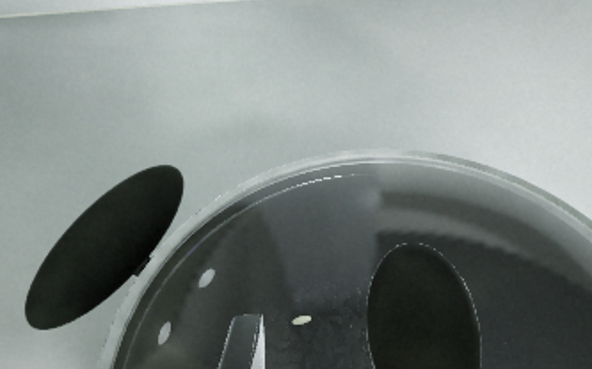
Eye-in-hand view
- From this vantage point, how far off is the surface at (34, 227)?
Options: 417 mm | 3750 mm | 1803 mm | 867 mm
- 417 mm
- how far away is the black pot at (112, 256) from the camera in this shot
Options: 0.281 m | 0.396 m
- 0.281 m
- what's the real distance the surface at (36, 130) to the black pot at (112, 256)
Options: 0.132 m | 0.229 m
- 0.229 m
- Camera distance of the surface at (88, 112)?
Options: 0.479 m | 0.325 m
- 0.479 m
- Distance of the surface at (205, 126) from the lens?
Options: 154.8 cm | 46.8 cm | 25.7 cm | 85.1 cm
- 46.8 cm
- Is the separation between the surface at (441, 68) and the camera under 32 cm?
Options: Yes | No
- No
